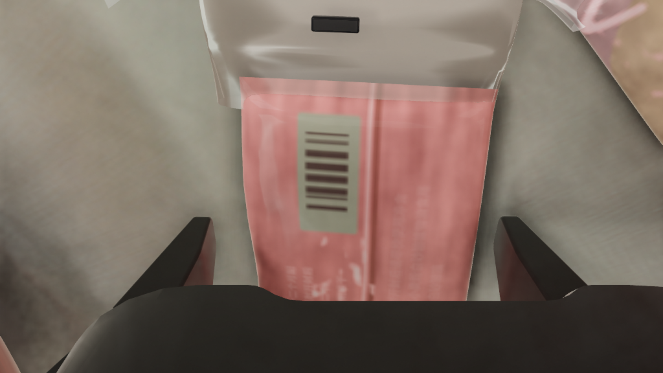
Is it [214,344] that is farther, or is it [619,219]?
[619,219]

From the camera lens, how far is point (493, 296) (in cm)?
17.1

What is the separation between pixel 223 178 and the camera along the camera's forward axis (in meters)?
0.162

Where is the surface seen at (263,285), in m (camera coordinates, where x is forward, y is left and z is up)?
(0.165, 0.017, -0.025)

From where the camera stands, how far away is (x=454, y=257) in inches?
5.95

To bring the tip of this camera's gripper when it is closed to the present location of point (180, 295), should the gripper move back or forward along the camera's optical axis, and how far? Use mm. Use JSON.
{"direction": "back", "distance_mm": 114}

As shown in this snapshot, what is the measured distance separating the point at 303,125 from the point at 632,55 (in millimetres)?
65

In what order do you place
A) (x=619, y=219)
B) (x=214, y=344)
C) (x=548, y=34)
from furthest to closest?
(x=619, y=219)
(x=548, y=34)
(x=214, y=344)

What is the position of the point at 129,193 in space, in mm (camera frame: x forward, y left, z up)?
(168, 52, -2)

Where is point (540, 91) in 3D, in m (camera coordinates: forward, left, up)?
(0.141, -0.045, 0.020)

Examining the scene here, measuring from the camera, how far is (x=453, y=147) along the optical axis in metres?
0.137

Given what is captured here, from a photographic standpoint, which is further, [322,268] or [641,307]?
[322,268]

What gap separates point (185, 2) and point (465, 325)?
0.122 meters

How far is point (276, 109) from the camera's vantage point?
13.9 cm

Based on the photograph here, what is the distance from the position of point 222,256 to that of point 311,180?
4.5 centimetres

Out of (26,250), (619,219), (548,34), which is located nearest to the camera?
(548,34)

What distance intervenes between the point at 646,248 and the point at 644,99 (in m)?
0.047

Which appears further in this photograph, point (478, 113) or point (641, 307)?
point (478, 113)

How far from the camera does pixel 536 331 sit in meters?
0.036

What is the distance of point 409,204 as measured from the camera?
14.4 cm

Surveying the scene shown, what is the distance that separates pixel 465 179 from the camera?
0.462ft

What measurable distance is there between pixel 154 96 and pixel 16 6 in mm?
36

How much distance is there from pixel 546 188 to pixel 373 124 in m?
0.046

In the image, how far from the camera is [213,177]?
16.2 cm

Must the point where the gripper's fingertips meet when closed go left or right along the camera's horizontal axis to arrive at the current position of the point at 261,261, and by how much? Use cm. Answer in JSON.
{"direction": "left", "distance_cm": 2.3}

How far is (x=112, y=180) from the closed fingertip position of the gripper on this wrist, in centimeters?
6.4

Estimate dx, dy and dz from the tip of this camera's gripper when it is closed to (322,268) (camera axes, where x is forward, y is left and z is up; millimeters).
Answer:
(2, 8, -9)
